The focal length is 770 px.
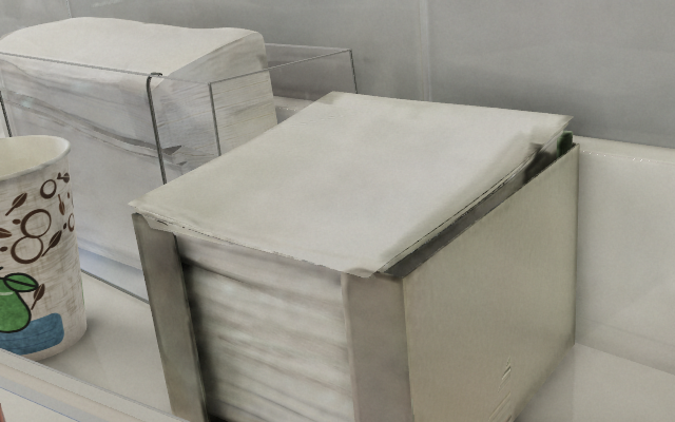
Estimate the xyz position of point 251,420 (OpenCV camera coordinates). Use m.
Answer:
(-0.040, 0.097, 0.355)

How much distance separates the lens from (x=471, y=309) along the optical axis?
297 mm

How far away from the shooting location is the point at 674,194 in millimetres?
342

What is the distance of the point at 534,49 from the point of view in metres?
0.389

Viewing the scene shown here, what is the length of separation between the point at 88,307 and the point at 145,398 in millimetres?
124

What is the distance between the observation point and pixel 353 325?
10.75 inches

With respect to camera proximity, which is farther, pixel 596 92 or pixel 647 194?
pixel 596 92

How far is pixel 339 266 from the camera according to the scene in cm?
26.4

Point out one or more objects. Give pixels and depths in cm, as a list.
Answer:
- metal napkin holder [475, 358]: 30.7 cm

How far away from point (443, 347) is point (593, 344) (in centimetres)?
15.1

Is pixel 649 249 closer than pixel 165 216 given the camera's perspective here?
No

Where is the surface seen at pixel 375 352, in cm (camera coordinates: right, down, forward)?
(1.4, 5.0, 27.1)

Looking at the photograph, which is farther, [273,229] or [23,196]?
[23,196]

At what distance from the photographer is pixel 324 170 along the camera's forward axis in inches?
13.42

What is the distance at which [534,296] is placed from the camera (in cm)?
34.8

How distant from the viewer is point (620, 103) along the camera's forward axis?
367 millimetres

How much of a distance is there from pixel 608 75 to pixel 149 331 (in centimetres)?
29.4

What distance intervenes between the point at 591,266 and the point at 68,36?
39.3 centimetres
